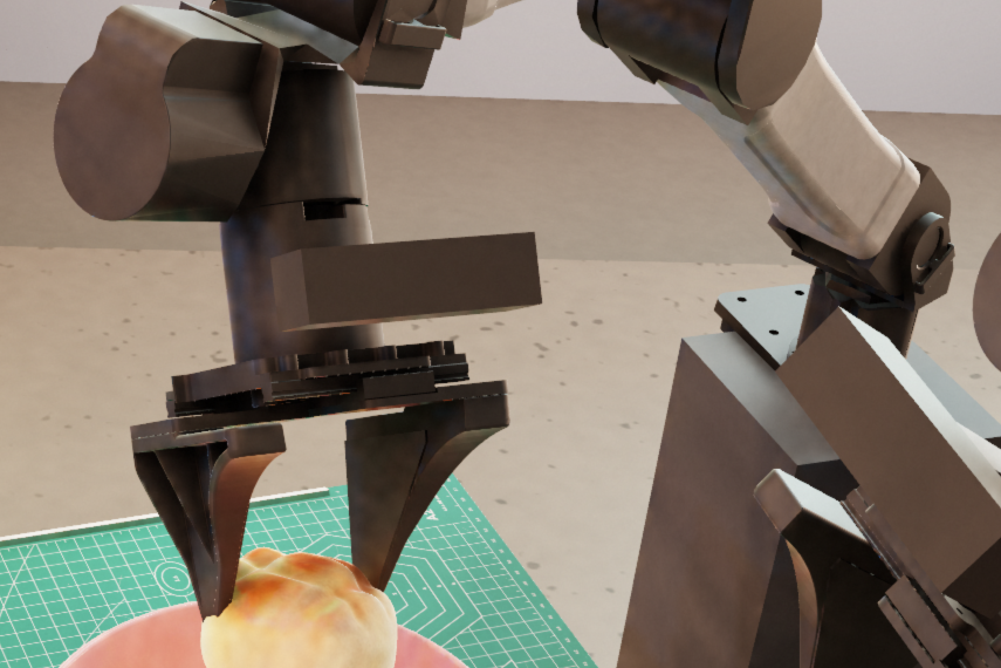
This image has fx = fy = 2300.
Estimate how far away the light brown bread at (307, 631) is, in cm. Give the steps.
Actual span ≈ 7.5 cm
Endpoints: (206, 618), (396, 643)
Span in the image = √((396 − 206)² + (643 − 618)²) = 192 px
Distance = focal length × actual span / span in the image = 2300 × 7.5 / 192 = 89.8 cm
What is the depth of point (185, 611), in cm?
99.4
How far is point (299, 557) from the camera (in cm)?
90.5
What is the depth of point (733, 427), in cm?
132.0
